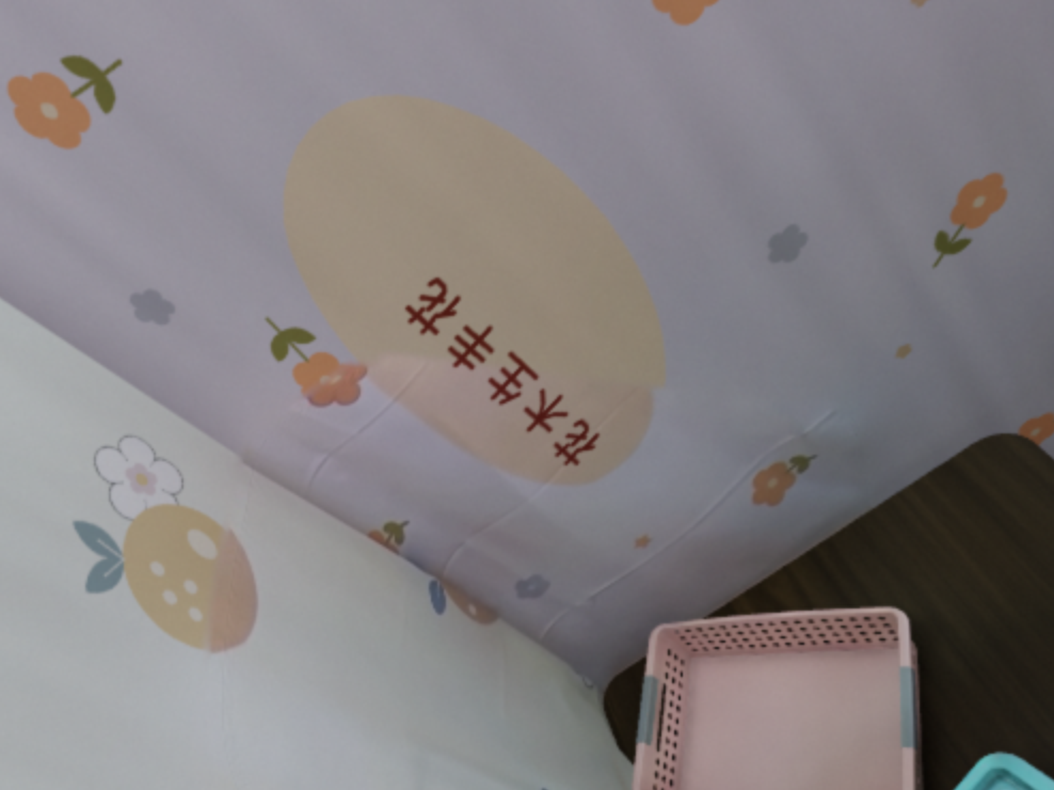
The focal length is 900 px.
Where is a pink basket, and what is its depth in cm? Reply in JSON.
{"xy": [809, 705], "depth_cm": 101.1}
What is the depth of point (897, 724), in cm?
94.1
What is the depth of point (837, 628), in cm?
98.5
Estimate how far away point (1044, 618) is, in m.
0.907
